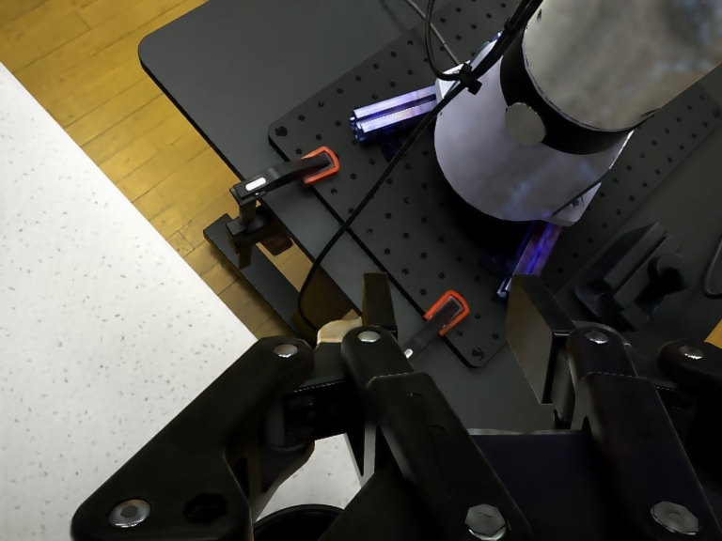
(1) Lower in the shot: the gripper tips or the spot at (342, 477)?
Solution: The spot at (342, 477)
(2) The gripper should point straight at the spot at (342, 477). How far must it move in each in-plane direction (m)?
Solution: 0.04 left; 0.22 down
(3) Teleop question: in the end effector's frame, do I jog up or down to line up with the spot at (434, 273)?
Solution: down
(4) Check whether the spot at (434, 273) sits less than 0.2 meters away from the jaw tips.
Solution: No
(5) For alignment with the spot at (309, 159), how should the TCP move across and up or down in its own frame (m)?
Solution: 0.06 left; 0.03 down
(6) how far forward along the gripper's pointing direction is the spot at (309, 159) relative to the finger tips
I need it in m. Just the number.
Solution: 0.36
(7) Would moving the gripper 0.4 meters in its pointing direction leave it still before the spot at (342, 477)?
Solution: No
